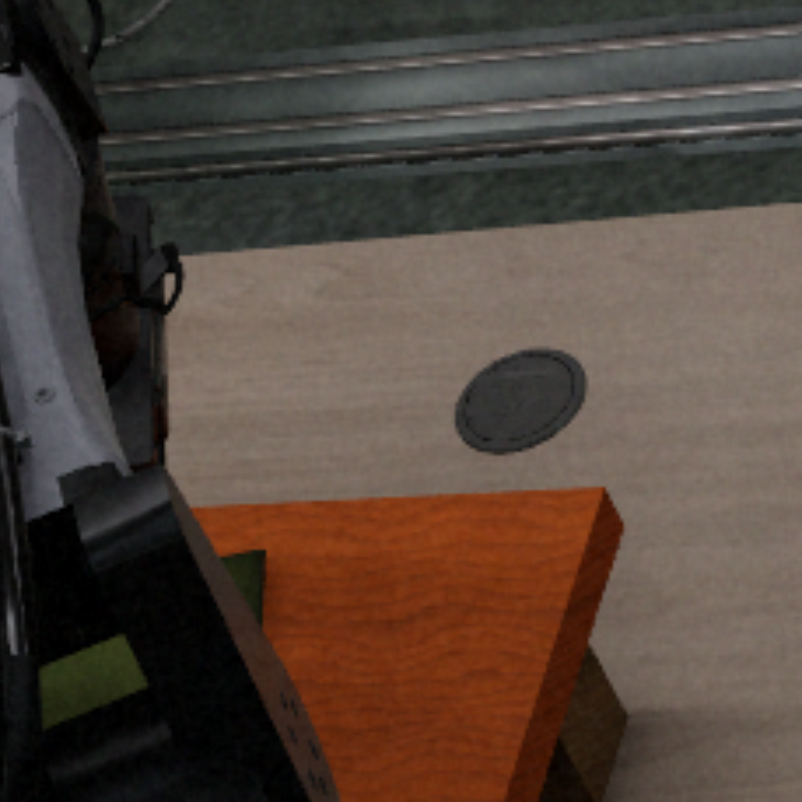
1. Depth to the dark grey round cable grommet, please. (in feet) Leave out the unit.
7.2
2. Does the dark grey round cable grommet have a width larger than 0.33 ft?
No
